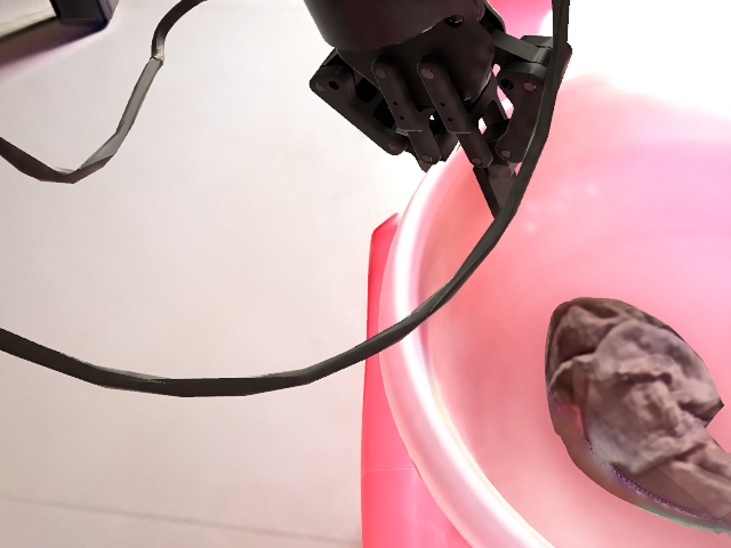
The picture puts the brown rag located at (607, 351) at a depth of 54.0 cm.
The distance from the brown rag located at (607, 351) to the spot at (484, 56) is 17.7 cm.
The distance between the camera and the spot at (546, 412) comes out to 55.4 cm.
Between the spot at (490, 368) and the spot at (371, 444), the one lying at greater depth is the spot at (371, 444).
